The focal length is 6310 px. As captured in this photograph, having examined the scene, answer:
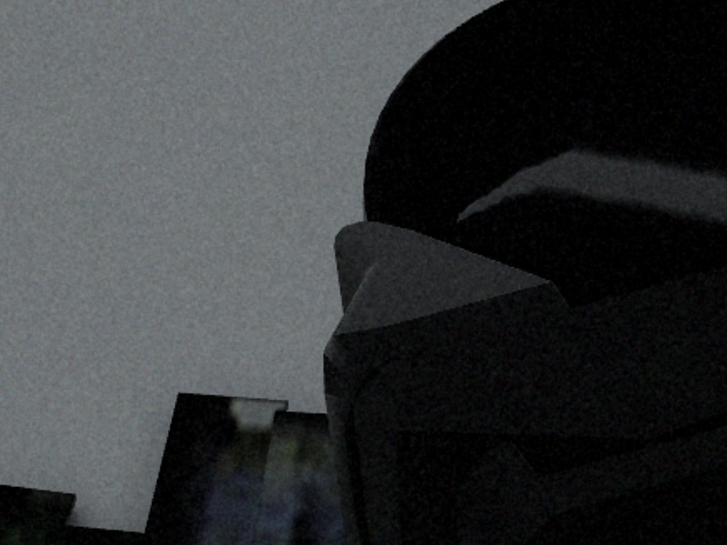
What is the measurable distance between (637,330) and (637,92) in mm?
100

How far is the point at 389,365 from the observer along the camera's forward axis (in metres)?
0.504

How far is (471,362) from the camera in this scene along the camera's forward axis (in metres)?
0.503

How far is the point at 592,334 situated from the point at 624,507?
0.99 inches

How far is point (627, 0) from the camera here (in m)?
0.607

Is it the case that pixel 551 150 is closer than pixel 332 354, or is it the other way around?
pixel 332 354

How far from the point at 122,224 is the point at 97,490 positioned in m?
0.048

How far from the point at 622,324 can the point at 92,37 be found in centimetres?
31.3

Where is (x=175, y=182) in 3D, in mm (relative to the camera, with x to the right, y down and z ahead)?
(-24, -11, 791)

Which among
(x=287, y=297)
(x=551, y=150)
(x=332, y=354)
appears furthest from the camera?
(x=287, y=297)

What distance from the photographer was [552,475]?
487 mm

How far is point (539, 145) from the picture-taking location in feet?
1.959

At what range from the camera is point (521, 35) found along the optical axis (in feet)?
1.981

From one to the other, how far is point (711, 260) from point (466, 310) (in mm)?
81

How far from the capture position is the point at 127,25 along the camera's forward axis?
814mm

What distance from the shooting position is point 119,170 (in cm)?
79.3

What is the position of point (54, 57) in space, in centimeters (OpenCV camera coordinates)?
(-4.0, -2.8, 81.0)

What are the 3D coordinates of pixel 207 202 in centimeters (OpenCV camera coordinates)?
(-1.9, -0.9, 78.8)

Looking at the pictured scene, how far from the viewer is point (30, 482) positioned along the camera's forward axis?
75.2 centimetres

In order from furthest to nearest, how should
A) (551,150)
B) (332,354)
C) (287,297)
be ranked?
(287,297), (551,150), (332,354)

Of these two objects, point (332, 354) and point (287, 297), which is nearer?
point (332, 354)
